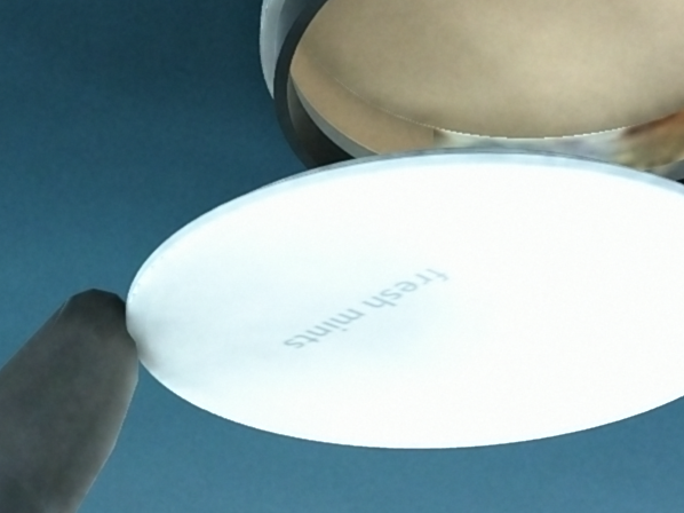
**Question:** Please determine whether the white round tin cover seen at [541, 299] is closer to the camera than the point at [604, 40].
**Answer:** yes

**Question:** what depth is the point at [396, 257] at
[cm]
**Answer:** 11.8 centimetres

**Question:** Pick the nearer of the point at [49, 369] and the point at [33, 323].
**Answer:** the point at [49, 369]

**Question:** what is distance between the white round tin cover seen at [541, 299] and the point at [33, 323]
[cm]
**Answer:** 15.2 centimetres

